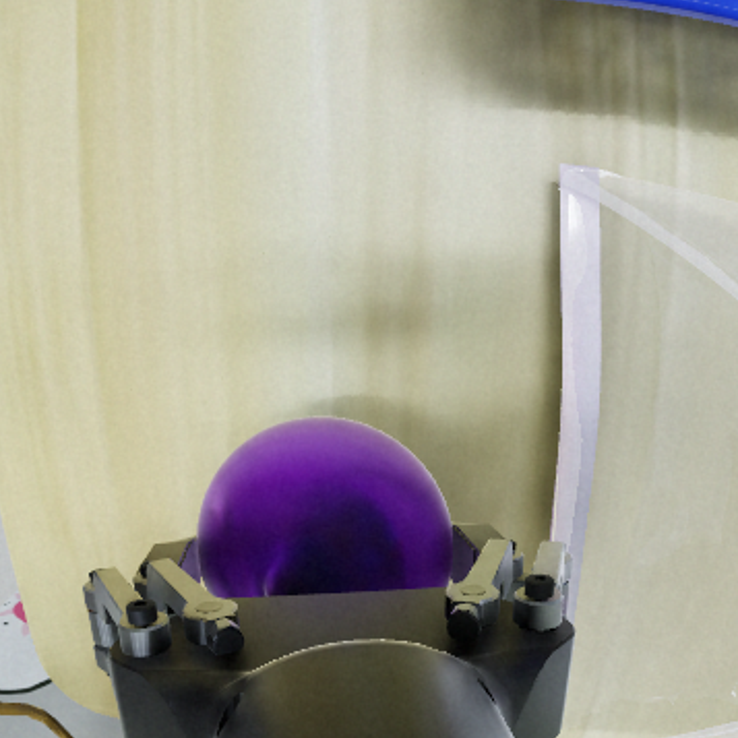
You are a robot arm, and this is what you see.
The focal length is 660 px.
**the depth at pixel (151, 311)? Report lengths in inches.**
~11.2 in

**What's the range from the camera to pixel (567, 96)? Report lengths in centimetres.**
~24.0 cm

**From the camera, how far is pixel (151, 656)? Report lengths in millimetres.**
~107 mm

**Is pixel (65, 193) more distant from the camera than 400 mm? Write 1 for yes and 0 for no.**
0

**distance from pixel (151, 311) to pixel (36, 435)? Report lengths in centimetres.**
~9.7 cm

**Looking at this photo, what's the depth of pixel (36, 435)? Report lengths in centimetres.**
~30.7 cm

